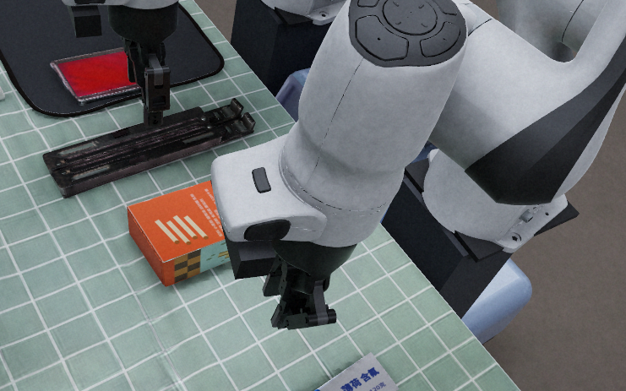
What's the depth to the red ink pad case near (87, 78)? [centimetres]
88.0 cm
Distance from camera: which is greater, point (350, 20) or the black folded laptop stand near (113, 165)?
the black folded laptop stand near (113, 165)
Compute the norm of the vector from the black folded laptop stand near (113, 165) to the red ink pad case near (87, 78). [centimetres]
16.0 cm
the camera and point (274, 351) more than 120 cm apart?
no
